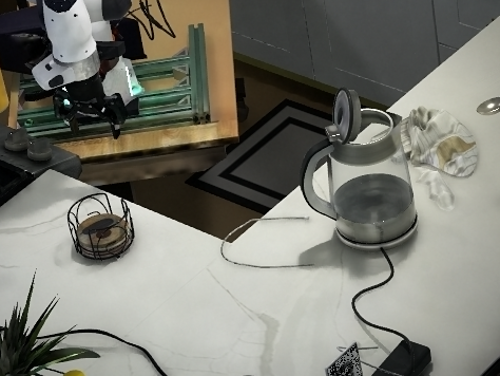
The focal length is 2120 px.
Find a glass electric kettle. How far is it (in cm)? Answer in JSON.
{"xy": [360, 156], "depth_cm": 391.0}
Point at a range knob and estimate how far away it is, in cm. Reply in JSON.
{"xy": [39, 148], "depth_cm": 445.6}
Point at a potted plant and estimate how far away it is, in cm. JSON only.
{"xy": [14, 359], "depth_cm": 354.8}
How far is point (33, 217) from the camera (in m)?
4.300
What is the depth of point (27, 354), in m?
3.592
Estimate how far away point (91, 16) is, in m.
4.162
